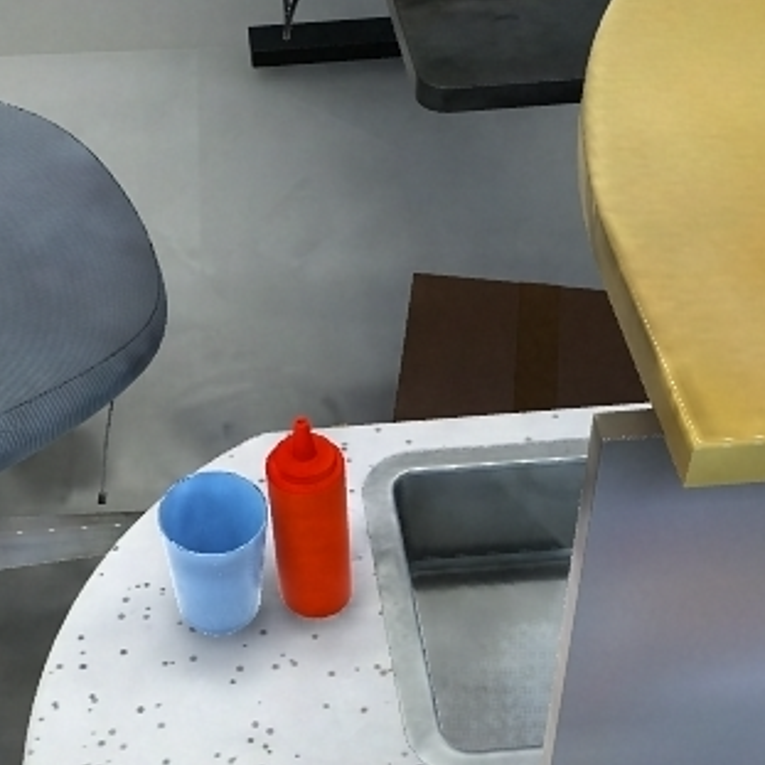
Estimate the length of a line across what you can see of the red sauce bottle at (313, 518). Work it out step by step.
Physical span ≈ 3.4 cm
Opposite edges: (270, 521), (348, 516)
Span in pixels = √((348 − 270)² + (521 − 516)²) = 78 px
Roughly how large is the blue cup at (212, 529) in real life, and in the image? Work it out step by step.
Physical span ≈ 7.6 cm
Opposite edges: (212, 469), (212, 634)
Span in pixels = 634 − 469 = 165 px
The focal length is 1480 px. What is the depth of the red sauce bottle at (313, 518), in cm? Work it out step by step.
Depth = focal length × physical span / span in pixels = 1480 × 3.4 / 78 = 64.5 cm
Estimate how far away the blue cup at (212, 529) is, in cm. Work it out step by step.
Depth = focal length × physical span / span in pixels = 1480 × 7.6 / 165 = 68.2 cm
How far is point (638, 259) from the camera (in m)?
0.22
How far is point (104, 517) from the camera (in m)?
1.30
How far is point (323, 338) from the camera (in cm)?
163.7
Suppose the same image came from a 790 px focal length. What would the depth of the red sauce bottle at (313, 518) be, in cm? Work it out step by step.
Depth = focal length × physical span / span in pixels = 790 × 3.4 / 78 = 34.4 cm
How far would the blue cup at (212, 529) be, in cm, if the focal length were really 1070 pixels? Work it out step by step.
Depth = focal length × physical span / span in pixels = 1070 × 7.6 / 165 = 49.3 cm
